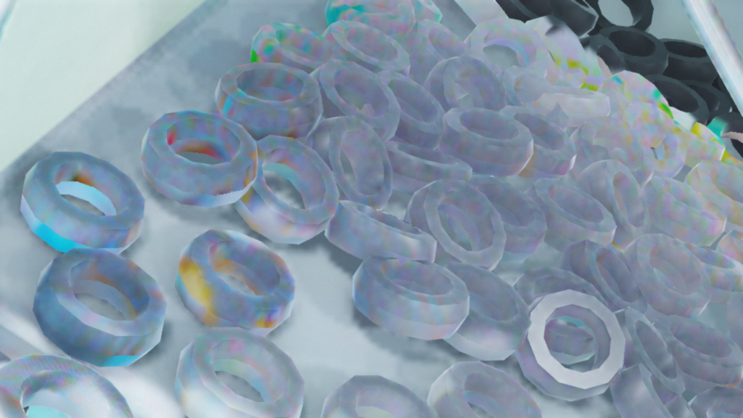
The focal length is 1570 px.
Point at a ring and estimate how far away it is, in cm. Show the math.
Pixel: (79, 274)
Opposite edges: (37, 284), (162, 330)
Apparent span = √((162 - 37)² + (330 - 284)²) = 133 px
True span ≈ 3.3 cm
Depth = focal length × true span / apparent span = 1570 × 3.3 / 133 = 39.0 cm
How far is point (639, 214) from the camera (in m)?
0.570
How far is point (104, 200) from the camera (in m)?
0.438
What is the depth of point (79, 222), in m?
0.413
